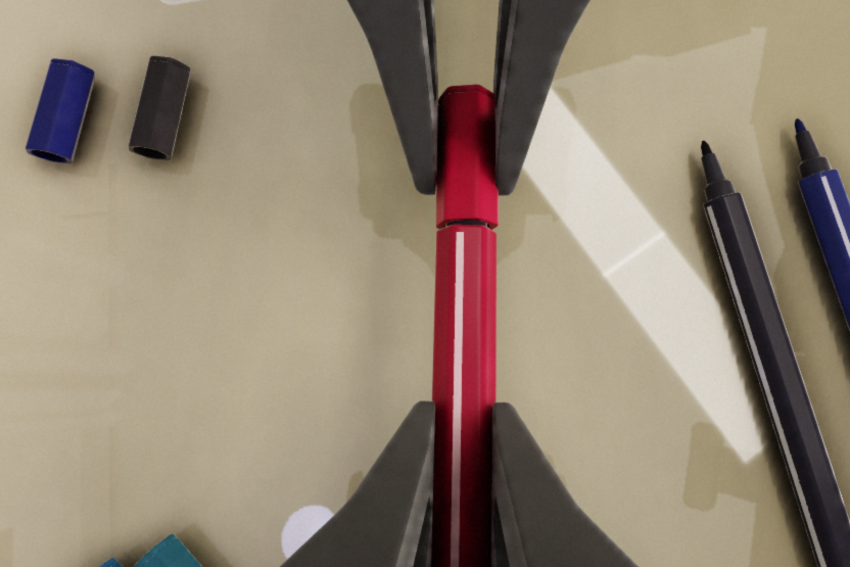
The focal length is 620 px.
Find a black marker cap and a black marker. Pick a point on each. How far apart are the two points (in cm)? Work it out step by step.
Black marker cap: at (163, 126), depth: about 16.4 cm
Black marker: at (735, 247), depth: about 16.1 cm
Offset in the image plane: about 15.4 cm
Depth offset = 16.4 - 16.1 = 0.3 cm
Total distance = sqrt(offset in the image plane^2 + depth offset^2) = sqrt(15.4^2 + 0.3^2) = 15.4 cm
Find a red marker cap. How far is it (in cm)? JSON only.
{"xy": [456, 144], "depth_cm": 11.2}
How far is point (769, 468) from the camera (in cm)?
15.9
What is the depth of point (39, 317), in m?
0.162
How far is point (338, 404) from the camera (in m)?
0.160
